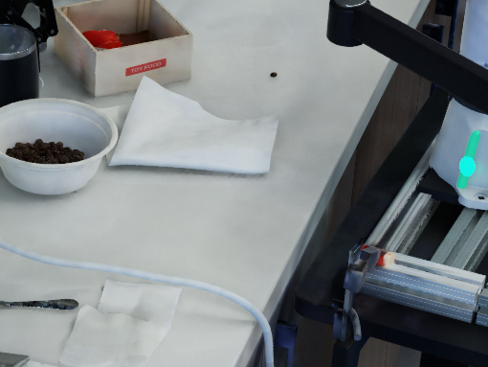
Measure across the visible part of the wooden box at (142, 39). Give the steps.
Real span ≈ 17.5 cm
Edge pixels: (57, 55), (190, 31)
Span in pixels = √((190 − 57)² + (55 − 31)²) = 135 px
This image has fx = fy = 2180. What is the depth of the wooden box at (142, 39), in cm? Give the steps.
Distance = focal length × real span ÷ span in pixels = 2180 × 17.5 ÷ 135 = 282.6 cm
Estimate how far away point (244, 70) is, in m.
2.727
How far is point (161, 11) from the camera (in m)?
2.731
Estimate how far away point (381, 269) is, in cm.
237.5
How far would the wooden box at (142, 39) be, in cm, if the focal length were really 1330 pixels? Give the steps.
Distance = focal length × real span ÷ span in pixels = 1330 × 17.5 ÷ 135 = 172.4 cm
